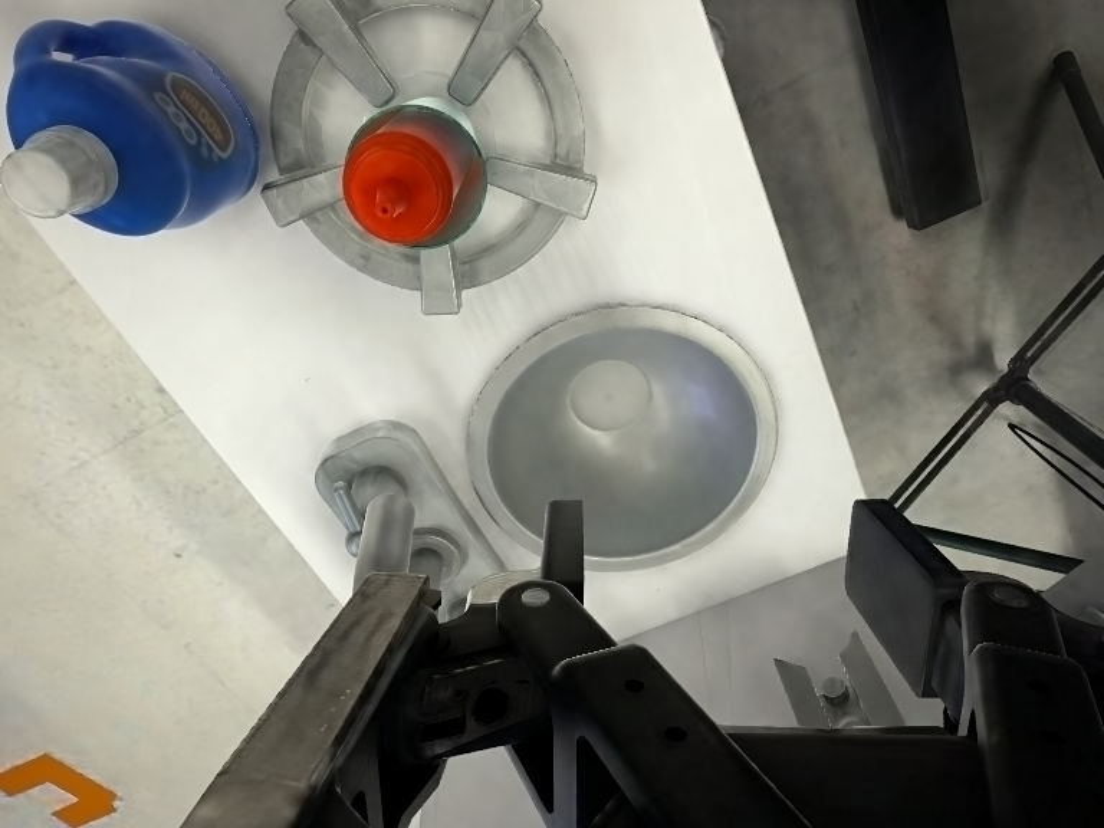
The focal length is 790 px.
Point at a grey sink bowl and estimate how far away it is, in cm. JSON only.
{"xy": [695, 457], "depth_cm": 47.0}
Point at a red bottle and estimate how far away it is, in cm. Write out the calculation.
Location: (393, 176)
Opposite edges: (352, 152), (455, 196)
Size in pixels = √((455 − 352)² + (196 − 152)²) = 112 px
True size ≈ 3.4 cm
Distance = focal length × true size ÷ size in pixels = 790 × 3.4 ÷ 112 = 24.0 cm
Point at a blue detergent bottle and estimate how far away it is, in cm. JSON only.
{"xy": [191, 163], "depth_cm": 26.9}
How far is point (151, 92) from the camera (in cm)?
26.1
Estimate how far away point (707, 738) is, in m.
0.083
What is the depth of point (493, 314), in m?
0.382
